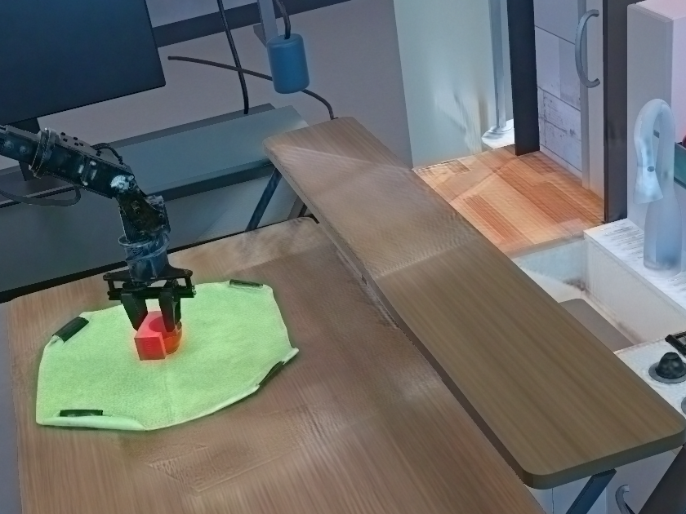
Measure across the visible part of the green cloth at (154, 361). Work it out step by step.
True size: about 29.1 cm
Edges: (37, 390), (286, 330)
Size in the image = sqrt((286 - 37)^2 + (390 - 330)^2) = 256 px
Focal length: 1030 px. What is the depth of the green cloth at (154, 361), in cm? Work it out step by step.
Depth = focal length * true size / size in the image = 1030 * 29.1 / 256 = 117.1 cm
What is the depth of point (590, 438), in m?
0.72
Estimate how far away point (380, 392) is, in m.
1.04
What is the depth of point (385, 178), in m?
1.17
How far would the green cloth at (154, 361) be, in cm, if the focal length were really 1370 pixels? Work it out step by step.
Depth = focal length * true size / size in the image = 1370 * 29.1 / 256 = 155.7 cm
